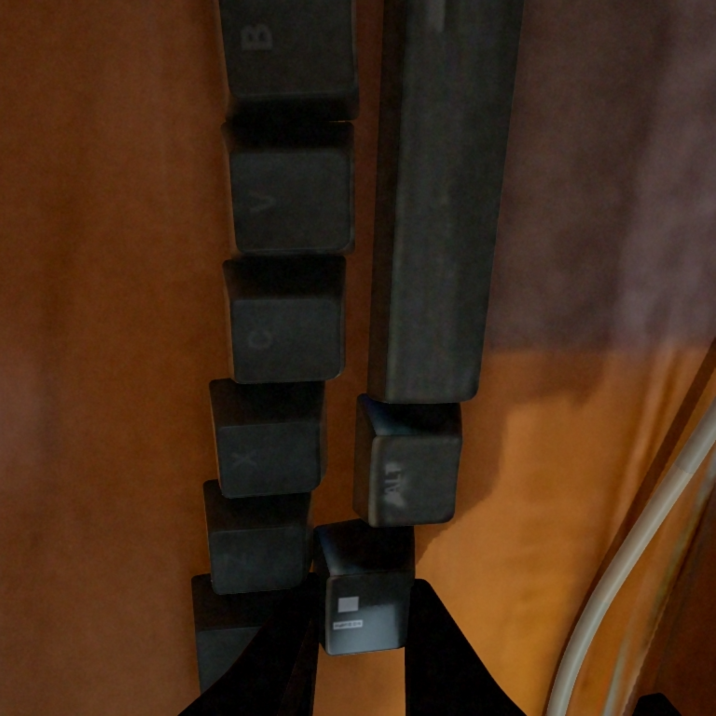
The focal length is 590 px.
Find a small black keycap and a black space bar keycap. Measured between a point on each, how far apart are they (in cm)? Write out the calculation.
Small black keycap: at (263, 451), depth ≈ 8.5 cm
Black space bar keycap: at (423, 125), depth ≈ 7.5 cm
Offset in the image plane ≈ 4.9 cm
Depth offset = 8.5 − 7.5 = 1.0 cm
Distance = √(offset in the image plane² + depth offset²) = √(4.9² + 1.0²) = 5.0 cm
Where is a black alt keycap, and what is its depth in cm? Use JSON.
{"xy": [396, 447], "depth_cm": 9.2}
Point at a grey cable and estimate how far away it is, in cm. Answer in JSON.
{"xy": [663, 502], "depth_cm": 11.9}
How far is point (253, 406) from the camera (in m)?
0.09
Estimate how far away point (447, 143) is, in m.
0.08
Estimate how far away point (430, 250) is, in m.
0.08
